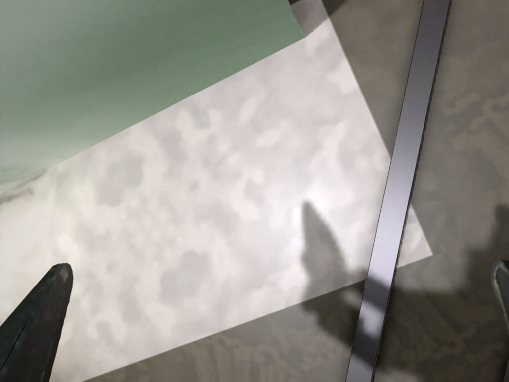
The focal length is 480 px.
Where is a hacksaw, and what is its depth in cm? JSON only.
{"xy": [400, 177], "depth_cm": 25.1}
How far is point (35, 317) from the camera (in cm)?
9.5
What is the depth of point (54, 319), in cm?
10.4
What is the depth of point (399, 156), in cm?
25.2
